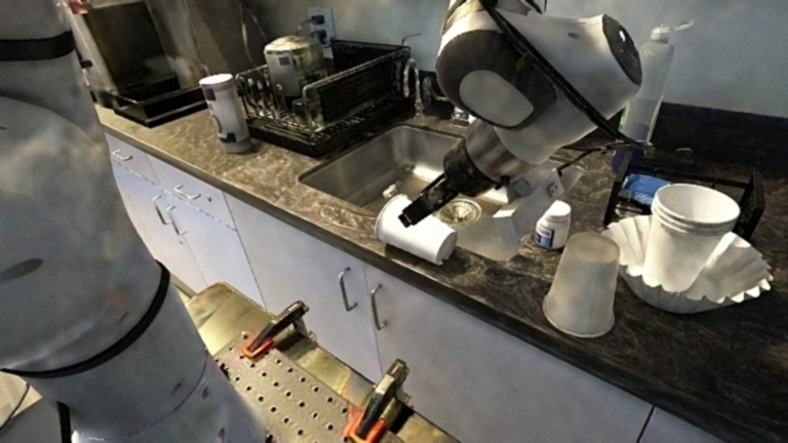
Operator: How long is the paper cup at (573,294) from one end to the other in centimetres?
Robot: 13.2 cm
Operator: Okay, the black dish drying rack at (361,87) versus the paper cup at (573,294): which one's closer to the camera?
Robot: the paper cup
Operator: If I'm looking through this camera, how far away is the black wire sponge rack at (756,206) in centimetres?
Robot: 55.9 cm
